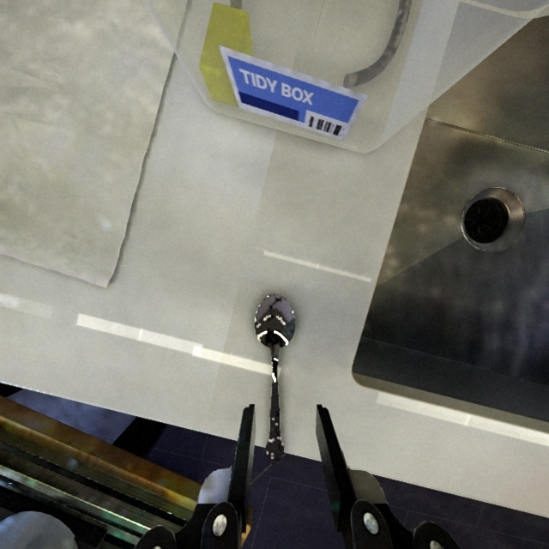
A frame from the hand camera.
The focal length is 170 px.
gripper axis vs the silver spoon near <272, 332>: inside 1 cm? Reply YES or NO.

NO.

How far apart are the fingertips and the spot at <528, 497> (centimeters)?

28.3

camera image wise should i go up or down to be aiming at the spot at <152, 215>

up

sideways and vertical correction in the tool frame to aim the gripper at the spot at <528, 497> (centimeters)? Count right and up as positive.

(24.3, -14.2)

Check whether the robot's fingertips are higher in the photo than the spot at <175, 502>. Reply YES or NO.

YES.

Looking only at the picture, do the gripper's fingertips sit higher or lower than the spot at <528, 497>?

Higher.

